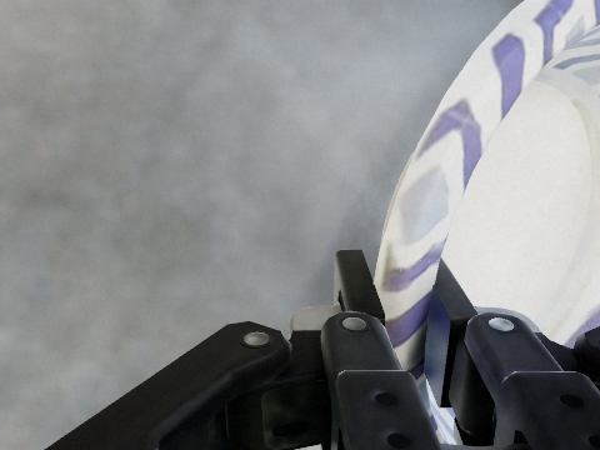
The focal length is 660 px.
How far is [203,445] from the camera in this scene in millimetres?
102

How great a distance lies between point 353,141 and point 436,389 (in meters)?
0.072

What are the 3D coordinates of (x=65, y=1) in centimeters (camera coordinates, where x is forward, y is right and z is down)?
(13.0, -4.7, -4.5)

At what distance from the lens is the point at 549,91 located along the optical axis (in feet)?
0.679

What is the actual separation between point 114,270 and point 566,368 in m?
0.098

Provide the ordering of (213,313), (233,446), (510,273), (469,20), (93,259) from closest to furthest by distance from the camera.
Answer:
1. (233,446)
2. (93,259)
3. (213,313)
4. (469,20)
5. (510,273)

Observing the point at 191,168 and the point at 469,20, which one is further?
the point at 469,20

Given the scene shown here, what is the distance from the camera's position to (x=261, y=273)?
17.8cm

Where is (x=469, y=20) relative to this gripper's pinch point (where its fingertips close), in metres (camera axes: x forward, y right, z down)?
(0.024, 0.028, -0.074)

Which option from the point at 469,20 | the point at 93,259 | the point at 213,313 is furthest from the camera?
the point at 469,20

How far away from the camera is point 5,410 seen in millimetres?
148

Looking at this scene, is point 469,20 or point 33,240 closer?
point 33,240

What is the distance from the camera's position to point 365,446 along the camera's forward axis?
84 millimetres

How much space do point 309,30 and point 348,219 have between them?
0.178 ft

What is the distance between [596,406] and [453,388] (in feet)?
0.140

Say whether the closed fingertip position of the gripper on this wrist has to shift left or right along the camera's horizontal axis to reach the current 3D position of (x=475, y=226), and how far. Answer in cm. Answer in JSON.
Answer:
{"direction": "right", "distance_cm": 3.3}

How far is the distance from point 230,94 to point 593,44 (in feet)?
0.329

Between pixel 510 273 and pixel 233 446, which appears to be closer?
pixel 233 446

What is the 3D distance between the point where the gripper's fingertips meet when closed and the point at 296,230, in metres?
0.028

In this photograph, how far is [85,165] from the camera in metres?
0.142

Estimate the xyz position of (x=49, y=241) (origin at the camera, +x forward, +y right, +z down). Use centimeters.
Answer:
(14.3, -5.5, 0.4)

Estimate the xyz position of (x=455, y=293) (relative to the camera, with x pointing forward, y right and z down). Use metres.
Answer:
(0.143, 0.033, 0.014)

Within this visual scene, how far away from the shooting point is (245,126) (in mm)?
162

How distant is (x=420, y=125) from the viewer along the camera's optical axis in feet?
0.640

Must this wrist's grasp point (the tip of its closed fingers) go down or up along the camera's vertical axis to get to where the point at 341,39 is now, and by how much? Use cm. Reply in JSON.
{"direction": "up", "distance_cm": 6.3}

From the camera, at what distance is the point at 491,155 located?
0.201 metres
